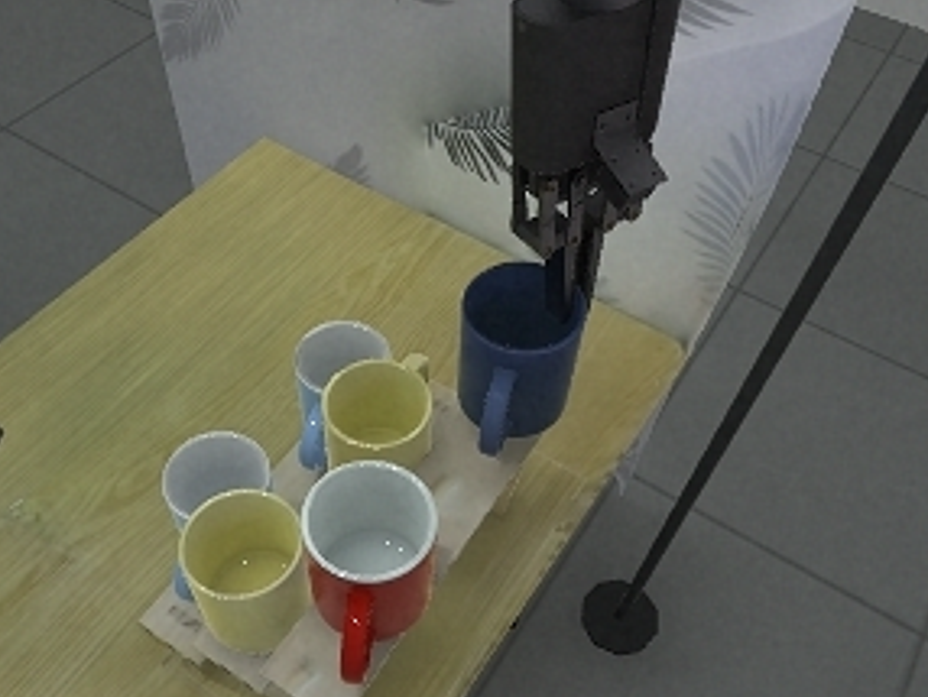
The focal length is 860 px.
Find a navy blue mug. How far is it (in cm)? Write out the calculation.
Position in the image: (501, 335)
Edges: (516, 436), (526, 263)
Size in the image = √((526 - 516)² + (436 - 263)²) = 173 px
Actual size ≈ 11.8 cm
Depth = focal length × actual size / size in the image = 860 × 11.8 / 173 = 58.7 cm
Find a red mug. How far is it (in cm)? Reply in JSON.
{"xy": [368, 604], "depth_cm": 48.4}
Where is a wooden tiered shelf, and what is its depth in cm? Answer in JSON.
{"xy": [309, 649], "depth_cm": 55.0}
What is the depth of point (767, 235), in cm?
211.0
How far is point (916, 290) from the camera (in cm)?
202.1
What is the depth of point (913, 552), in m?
1.624
